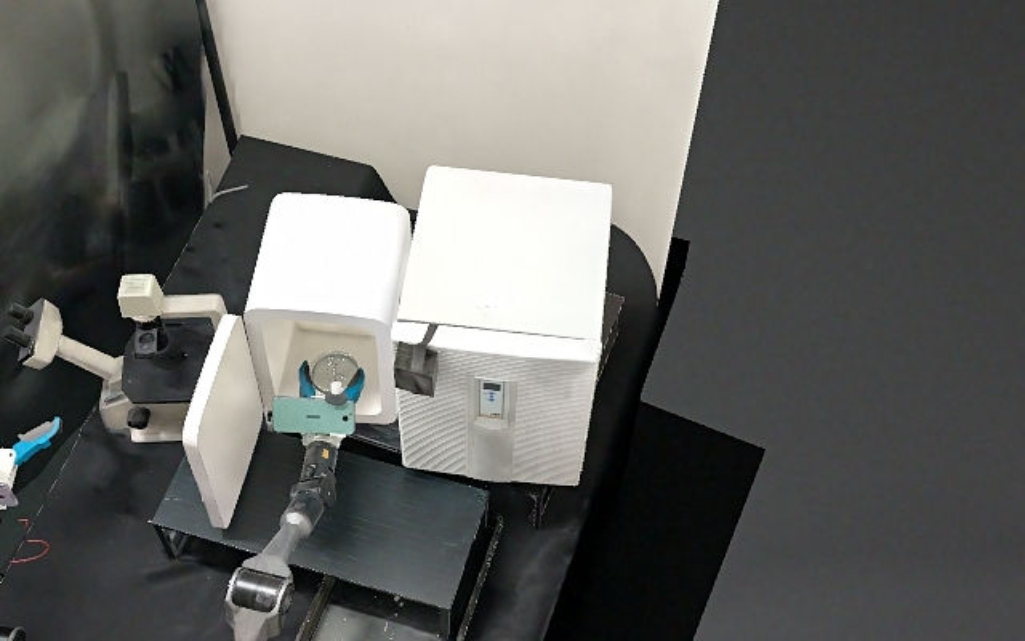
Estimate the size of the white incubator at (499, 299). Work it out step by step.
Actual span ~ 56.9 cm
Endpoints: (481, 478), (513, 174)
Span in the image = sqrt((513 - 481)**2 + (478 - 174)**2) = 306 px
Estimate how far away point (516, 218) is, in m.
2.21
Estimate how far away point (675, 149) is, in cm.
261.3
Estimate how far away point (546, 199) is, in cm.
223.9
